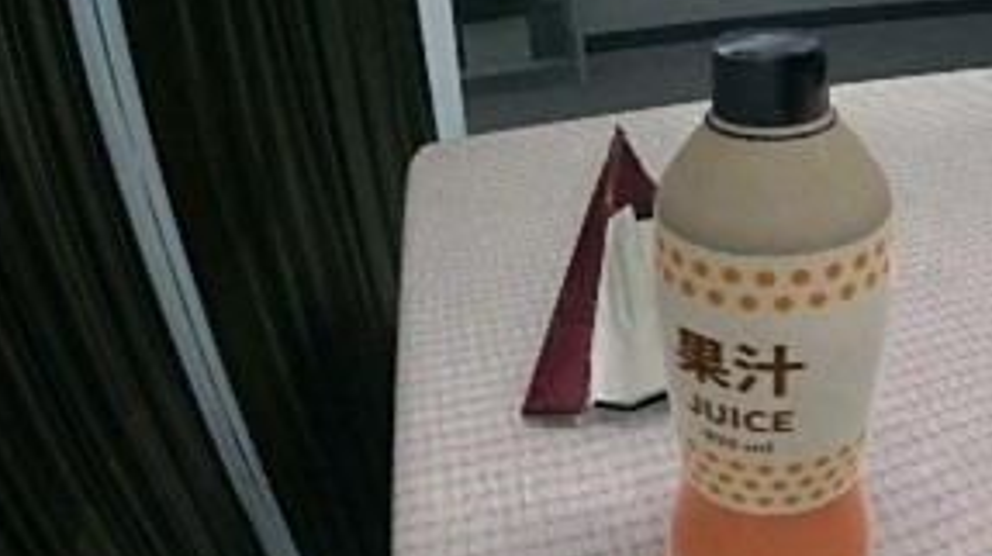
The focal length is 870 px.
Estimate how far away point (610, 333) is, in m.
0.432
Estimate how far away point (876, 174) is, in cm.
20.1
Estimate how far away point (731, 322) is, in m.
0.199
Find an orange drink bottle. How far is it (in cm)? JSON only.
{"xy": [803, 298], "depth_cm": 19.2}
